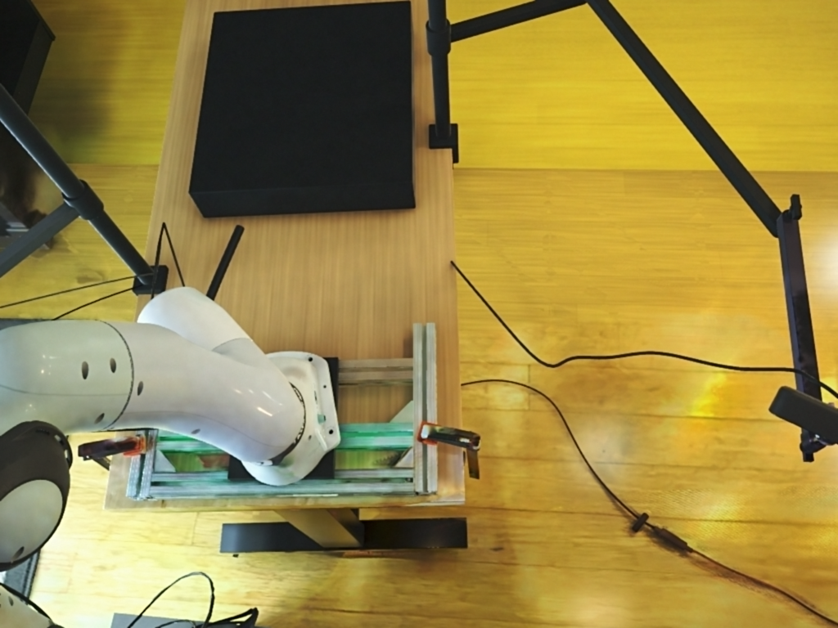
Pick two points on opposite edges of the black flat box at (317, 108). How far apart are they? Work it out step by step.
Actual span ~ 42.3 cm
Edges: (199, 114), (414, 104)
Span in the image = sqrt((414 - 199)**2 + (114 - 104)**2) = 215 px
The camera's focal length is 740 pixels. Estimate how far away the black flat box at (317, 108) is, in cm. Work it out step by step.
Depth = focal length * actual span / span in the image = 740 * 42.3 / 215 = 145.6 cm
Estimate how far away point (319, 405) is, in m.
1.22
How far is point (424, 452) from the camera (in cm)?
120.8
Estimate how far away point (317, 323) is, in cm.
134.7
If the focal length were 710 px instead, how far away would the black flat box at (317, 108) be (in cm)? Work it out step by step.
Depth = focal length * actual span / span in the image = 710 * 42.3 / 215 = 139.7 cm
